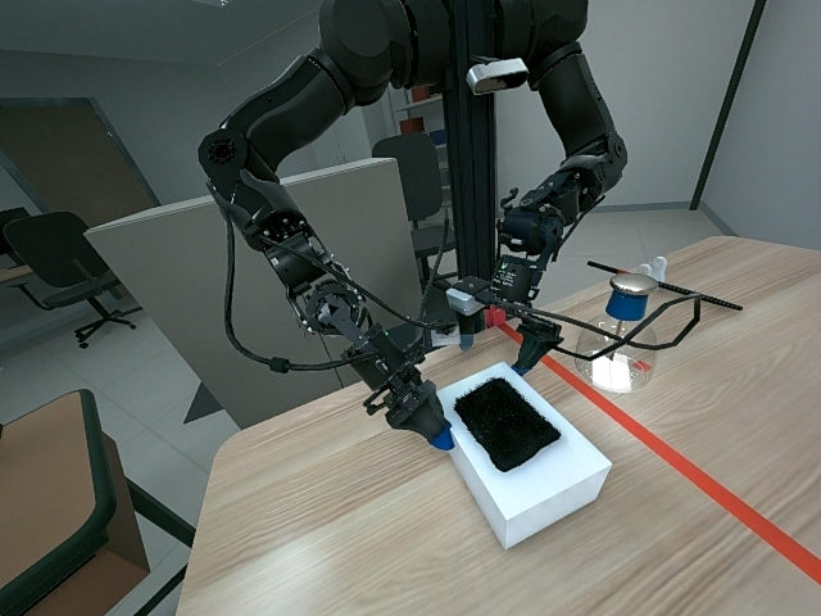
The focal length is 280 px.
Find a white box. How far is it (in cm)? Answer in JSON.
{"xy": [558, 479], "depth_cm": 24.8}
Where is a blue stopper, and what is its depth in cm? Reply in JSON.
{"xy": [635, 294], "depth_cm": 32.8}
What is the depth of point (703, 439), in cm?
32.5
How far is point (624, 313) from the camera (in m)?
0.349
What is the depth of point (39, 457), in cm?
48.6
